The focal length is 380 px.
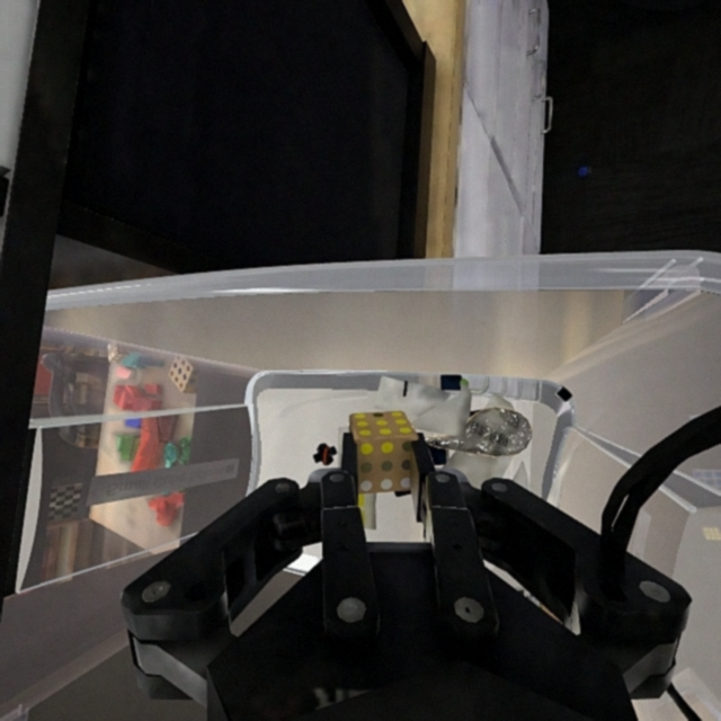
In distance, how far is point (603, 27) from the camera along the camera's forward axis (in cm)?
119.2

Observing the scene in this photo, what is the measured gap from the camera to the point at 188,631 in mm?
86

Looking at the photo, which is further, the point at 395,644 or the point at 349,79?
the point at 349,79

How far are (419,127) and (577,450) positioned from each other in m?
0.403

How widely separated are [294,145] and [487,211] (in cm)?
43.6

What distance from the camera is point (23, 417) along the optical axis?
15.4 cm

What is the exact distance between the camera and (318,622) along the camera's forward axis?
0.279 feet

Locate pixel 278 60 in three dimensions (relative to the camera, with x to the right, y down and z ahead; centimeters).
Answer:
(-6.4, -23.4, 29.7)

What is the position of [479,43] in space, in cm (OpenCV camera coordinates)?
(18.2, -48.5, 58.2)

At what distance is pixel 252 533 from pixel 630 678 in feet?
0.321

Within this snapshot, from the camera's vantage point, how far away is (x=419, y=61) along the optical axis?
0.469 metres

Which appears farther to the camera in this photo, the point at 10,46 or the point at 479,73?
the point at 479,73

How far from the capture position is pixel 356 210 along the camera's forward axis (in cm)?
38.9

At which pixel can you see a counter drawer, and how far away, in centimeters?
(479, 67), 58.5 centimeters

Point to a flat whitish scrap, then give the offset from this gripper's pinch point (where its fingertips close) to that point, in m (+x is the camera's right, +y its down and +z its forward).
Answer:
(391, 392), offset (0.024, -0.008, 0.240)

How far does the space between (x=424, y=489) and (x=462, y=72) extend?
61.4 centimetres

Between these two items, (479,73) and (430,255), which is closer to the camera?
(430,255)

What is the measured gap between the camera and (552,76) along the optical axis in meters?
1.260

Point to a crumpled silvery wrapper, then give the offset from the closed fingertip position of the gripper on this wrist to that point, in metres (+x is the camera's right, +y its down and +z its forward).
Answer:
(493, 428), offset (0.118, 0.022, 0.184)

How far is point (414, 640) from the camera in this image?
0.081 metres
